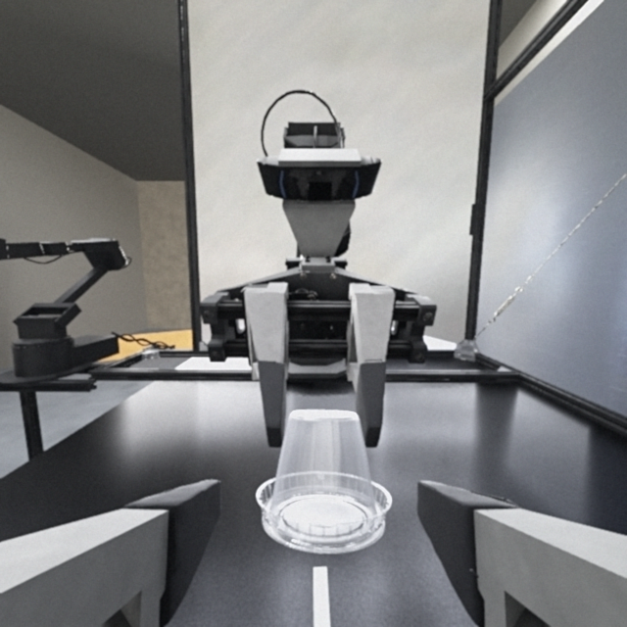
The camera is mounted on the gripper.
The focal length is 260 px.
> What's the z-distance of the surface at (x=345, y=599) from the camera?
That's 6.6 inches.
> gap between jaw tips and the surface at (x=402, y=579)?
6.5 inches in a straight line.
> Is the surface at (x=270, y=607) further left than the gripper is?
yes
> What would it take, sideways and vertically, for the arm to point at the surface at (x=345, y=599)?
Shift 0.7 inches to the right and 4.8 inches down.
> Along the approach axis only, how far from the fingertips to the surface at (x=270, y=607)?
3.2 inches forward.
